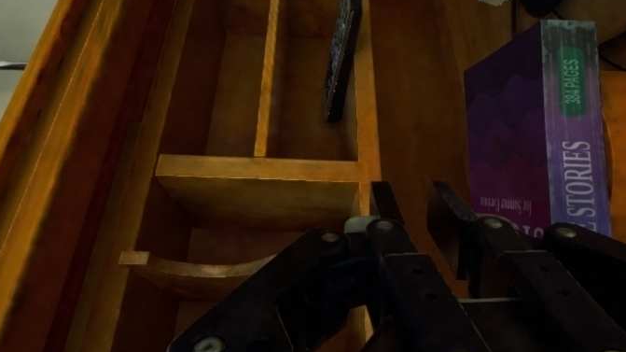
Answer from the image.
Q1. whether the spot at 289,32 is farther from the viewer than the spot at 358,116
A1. yes

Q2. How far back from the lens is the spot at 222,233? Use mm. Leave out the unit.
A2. 448

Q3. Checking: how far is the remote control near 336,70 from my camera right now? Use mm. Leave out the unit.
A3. 396

